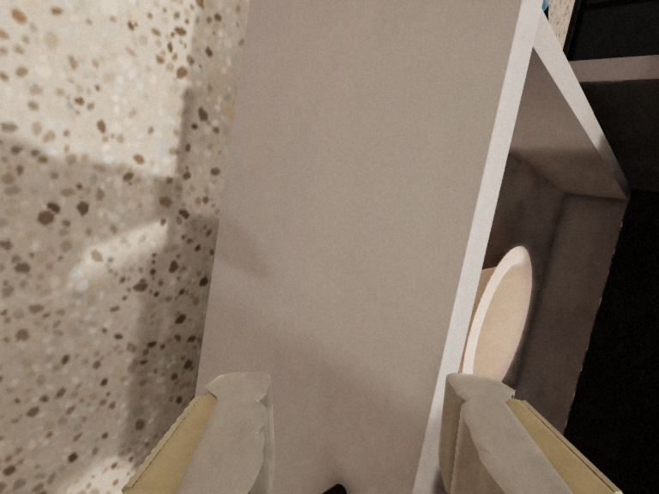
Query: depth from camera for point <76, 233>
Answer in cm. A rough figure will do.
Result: Around 24 cm.
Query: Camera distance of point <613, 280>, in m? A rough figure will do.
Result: Around 0.73 m.
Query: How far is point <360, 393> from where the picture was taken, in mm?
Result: Around 156 mm.
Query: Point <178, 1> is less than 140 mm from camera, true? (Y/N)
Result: N.
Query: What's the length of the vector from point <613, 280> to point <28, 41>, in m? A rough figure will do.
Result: Around 0.88 m.
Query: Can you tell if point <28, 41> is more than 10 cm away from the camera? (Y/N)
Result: Y.
